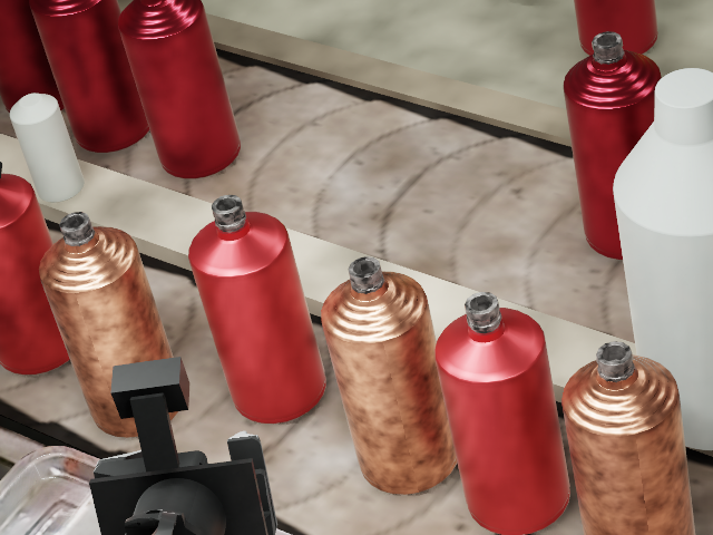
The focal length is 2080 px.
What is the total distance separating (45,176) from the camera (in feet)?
6.32

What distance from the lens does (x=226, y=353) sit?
1.65 meters

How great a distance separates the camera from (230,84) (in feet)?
6.80

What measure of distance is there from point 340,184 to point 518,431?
19.40 inches

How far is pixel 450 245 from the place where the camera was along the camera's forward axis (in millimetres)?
1823

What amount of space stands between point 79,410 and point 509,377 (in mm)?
454

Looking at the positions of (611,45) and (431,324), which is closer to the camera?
(431,324)

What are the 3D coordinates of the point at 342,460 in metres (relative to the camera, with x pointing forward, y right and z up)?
(1.649, -0.011, -0.153)

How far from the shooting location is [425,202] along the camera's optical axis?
1876mm

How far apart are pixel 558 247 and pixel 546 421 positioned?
1.072 ft

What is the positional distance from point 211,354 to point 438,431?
0.27 metres

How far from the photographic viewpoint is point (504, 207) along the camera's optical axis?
1.85 metres

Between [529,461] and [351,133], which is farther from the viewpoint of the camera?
[351,133]

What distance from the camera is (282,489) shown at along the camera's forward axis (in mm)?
1637

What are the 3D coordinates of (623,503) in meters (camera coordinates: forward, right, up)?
(1.431, 0.183, -0.162)

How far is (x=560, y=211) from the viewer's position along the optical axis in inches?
72.11

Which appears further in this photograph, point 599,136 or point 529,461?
point 599,136
